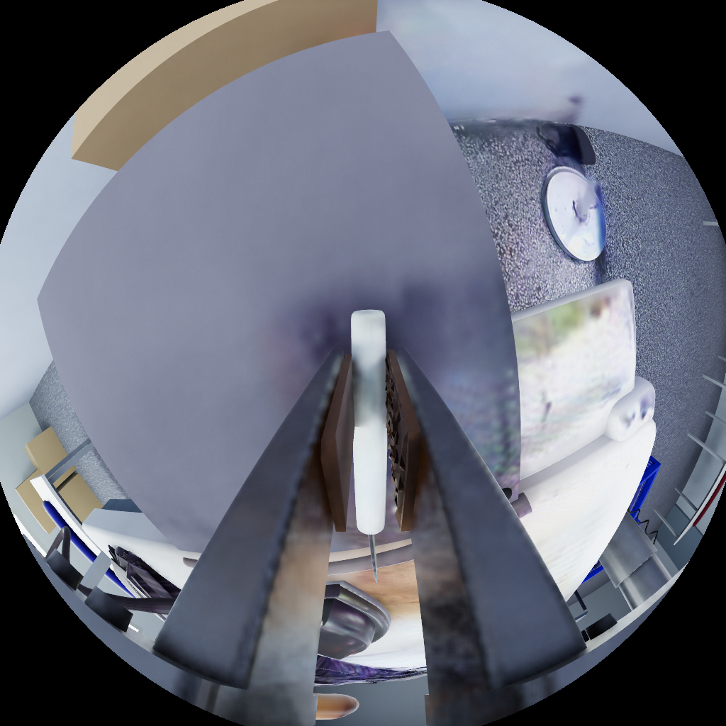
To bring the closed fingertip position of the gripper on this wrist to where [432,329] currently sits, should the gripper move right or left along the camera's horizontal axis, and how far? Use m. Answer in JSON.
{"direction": "right", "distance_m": 0.025}

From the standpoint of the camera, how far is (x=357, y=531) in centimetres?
14.0

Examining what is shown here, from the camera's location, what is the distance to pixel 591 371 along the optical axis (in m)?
0.118

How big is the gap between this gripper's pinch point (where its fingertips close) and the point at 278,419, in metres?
0.052

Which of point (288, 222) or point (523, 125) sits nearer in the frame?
point (288, 222)

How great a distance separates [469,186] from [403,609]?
1.132 ft

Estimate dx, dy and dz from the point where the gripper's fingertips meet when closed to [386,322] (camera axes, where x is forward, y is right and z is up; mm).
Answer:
(13, 7, 23)

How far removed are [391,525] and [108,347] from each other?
204 mm

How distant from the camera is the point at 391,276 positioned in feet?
0.308

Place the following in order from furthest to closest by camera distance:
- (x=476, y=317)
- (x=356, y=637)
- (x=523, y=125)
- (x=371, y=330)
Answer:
(x=523, y=125), (x=356, y=637), (x=476, y=317), (x=371, y=330)

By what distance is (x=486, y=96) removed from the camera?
1.747 feet

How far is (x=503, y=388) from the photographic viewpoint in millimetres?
107

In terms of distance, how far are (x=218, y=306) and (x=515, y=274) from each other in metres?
1.149

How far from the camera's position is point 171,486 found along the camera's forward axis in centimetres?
13.7

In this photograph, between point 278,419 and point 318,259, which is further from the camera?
point 278,419

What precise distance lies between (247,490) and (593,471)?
211mm

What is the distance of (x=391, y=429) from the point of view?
0.226 feet

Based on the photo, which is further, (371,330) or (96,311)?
(96,311)

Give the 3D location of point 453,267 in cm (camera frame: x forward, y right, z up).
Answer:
(9.2, 3.4, 3.6)

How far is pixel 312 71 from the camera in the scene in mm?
62

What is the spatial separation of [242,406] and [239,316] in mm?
42

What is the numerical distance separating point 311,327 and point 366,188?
0.191 feet

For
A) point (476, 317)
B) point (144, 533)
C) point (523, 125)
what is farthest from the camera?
point (523, 125)

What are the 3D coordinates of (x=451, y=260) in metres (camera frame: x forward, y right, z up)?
(0.091, 0.034, 0.039)

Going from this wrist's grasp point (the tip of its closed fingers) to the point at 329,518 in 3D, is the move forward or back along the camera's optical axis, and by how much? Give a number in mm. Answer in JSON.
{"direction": "back", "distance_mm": 43}

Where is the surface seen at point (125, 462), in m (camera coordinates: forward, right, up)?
(0.135, -0.184, -0.077)

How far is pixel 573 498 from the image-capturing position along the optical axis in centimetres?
13.2
